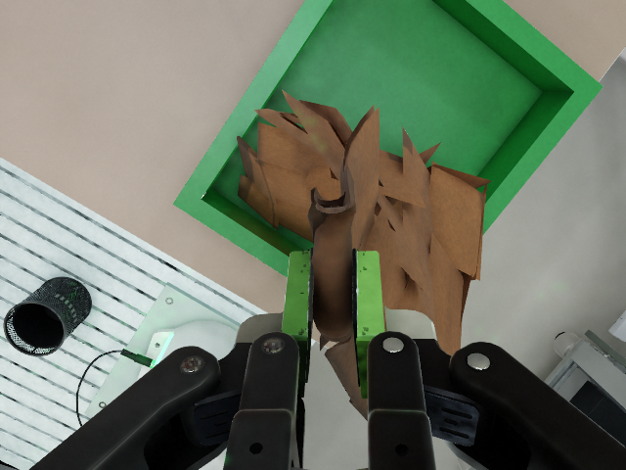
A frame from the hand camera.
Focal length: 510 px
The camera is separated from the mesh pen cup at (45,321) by 30.5 inches.
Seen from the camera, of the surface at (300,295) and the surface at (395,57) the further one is the surface at (395,57).
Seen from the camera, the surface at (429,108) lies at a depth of 23.5 inches.
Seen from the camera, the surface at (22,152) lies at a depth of 23.4 inches.
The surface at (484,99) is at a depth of 23.5 inches.
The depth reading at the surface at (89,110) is 23.0 inches.
